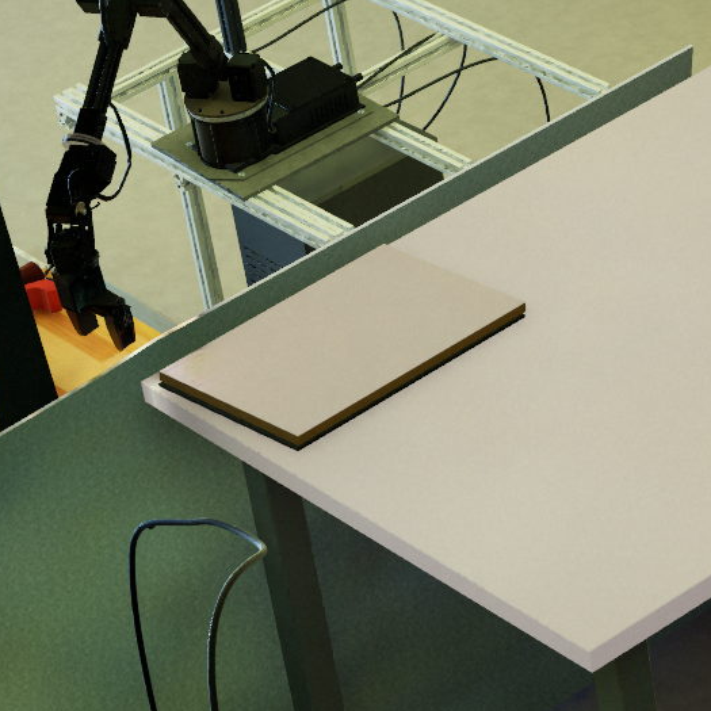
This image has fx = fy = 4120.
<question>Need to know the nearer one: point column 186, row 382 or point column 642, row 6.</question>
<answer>point column 186, row 382</answer>
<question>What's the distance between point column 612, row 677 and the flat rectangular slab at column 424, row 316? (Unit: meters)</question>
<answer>0.5 meters</answer>
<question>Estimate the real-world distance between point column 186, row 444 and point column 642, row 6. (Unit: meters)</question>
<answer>2.0 meters</answer>
